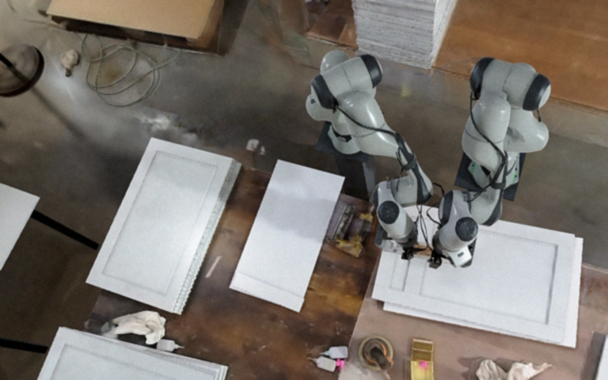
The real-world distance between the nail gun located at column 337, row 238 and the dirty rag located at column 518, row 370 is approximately 0.78 m.
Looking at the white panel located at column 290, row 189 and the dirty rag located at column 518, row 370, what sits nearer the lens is the dirty rag.
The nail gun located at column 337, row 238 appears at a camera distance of 2.21 m.
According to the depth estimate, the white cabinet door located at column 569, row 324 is 1.97 m from the camera.
